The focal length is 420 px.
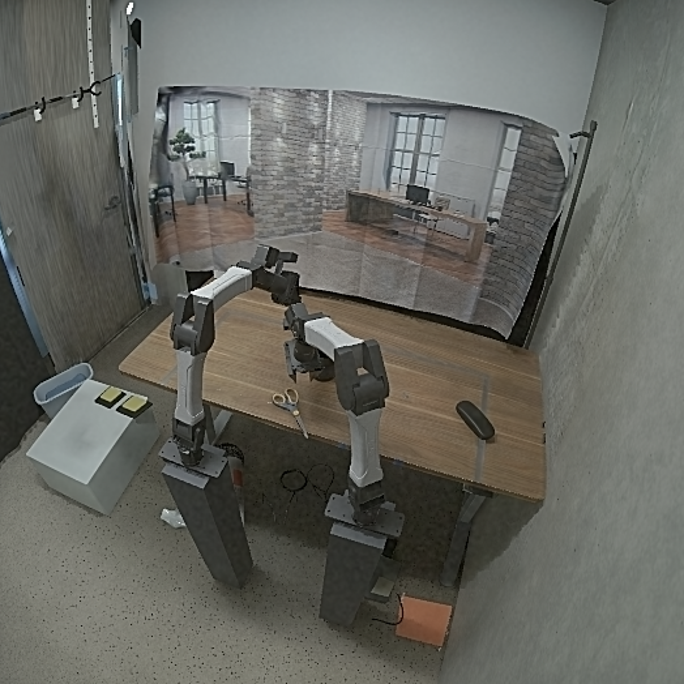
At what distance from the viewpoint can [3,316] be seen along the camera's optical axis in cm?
176.5

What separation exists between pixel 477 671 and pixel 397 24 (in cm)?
266.0

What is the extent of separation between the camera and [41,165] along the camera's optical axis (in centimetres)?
178.8

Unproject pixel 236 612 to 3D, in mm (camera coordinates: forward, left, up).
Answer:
(1488, 453, -1131)

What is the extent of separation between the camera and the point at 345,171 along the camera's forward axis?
4.681ft

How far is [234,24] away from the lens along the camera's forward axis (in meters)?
1.837

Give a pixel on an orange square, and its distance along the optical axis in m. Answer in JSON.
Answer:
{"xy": [426, 614], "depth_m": 1.539}

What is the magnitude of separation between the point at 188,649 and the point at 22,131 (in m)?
2.613

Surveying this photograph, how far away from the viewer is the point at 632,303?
2.884 feet

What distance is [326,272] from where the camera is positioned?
1.693 meters

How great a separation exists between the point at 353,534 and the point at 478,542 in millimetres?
979

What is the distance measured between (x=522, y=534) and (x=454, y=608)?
704mm

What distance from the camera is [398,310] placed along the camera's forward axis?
5.857 ft

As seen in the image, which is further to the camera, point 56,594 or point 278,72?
point 278,72

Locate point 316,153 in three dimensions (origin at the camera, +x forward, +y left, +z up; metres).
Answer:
(1.413, 0.090, 0.676)

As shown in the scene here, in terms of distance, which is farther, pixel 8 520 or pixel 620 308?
pixel 8 520

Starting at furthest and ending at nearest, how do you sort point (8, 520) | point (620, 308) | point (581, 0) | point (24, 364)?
1. point (24, 364)
2. point (8, 520)
3. point (581, 0)
4. point (620, 308)

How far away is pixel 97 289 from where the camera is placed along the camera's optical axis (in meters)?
2.522
